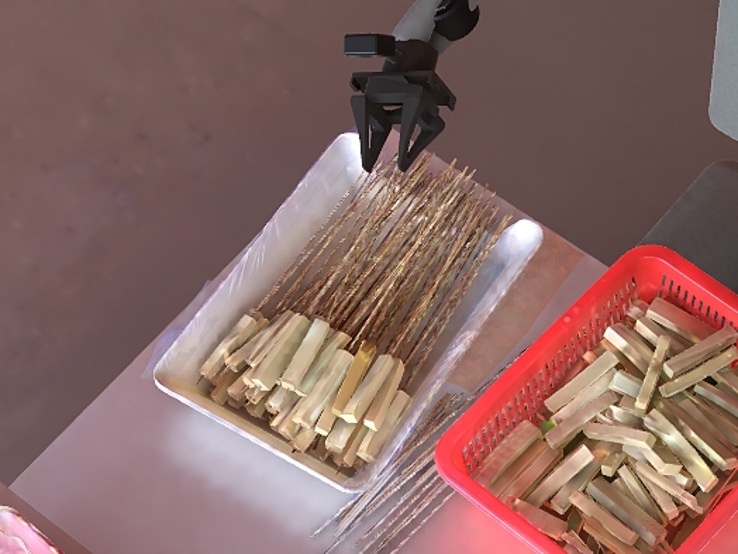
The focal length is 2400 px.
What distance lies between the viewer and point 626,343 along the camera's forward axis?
2.504 metres

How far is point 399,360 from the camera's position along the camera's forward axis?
2517 millimetres

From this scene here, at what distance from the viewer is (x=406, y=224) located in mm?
2600

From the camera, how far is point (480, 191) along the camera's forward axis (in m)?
2.707

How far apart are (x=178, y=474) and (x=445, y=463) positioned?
307 millimetres

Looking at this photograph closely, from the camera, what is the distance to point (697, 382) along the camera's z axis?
8.093 feet

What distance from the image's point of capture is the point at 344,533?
8.160 ft

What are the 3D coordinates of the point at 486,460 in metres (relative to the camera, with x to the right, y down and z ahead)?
(0.121, 0.189, 2.474)

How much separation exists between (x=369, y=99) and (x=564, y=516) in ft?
1.602

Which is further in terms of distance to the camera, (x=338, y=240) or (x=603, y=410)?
(x=338, y=240)

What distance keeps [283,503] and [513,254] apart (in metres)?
0.378

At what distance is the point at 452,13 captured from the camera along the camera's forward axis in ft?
8.418

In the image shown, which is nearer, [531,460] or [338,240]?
[531,460]

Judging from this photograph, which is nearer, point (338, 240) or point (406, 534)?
point (406, 534)

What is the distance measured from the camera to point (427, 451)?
252.5 centimetres

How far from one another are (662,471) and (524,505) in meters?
0.149

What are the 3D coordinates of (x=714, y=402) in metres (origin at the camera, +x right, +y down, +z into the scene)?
(0.355, 0.129, 2.458)
